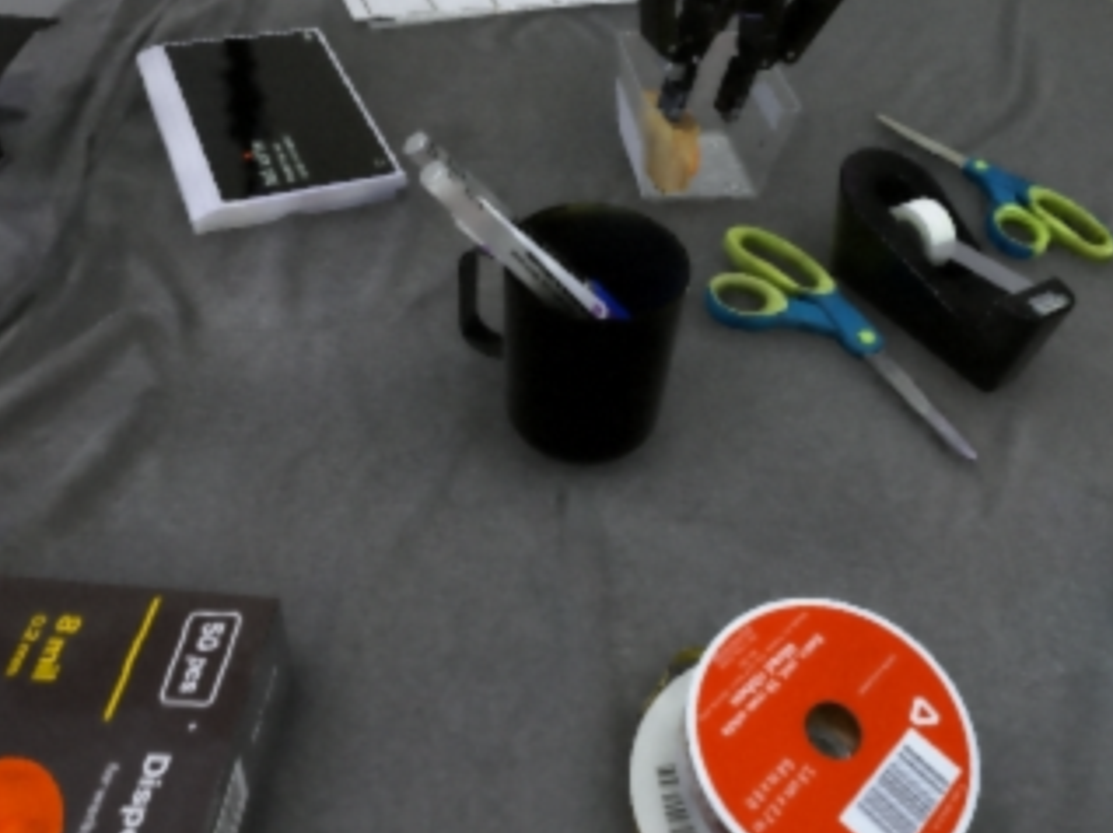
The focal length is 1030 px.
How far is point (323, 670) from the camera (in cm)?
40.1
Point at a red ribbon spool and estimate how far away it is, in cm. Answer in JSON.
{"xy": [894, 729], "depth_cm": 35.0}
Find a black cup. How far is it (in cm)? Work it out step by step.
Pixel: (579, 376)
Opposite edges: (574, 203), (574, 464)
Apparent size = 464 - 203 = 261 px
True size ≈ 12.3 cm
Depth = focal length * true size / apparent size = 1030 * 12.3 / 261 = 48.5 cm
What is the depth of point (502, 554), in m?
0.46
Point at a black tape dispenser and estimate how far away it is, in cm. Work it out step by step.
Pixel: (887, 229)
Opposite edges: (836, 188), (1038, 349)
Apparent size = sqrt((1038 - 836)^2 + (349 - 188)^2) = 258 px
True size ≈ 14.6 cm
Depth = focal length * true size / apparent size = 1030 * 14.6 / 258 = 58.3 cm
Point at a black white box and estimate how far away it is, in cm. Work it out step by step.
Pixel: (313, 138)
Opposite edges: (165, 142), (363, 106)
Apparent size = sqrt((363 - 165)^2 + (142 - 106)^2) = 201 px
True size ≈ 12.1 cm
Depth = focal length * true size / apparent size = 1030 * 12.1 / 201 = 62.0 cm
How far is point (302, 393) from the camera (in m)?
0.52
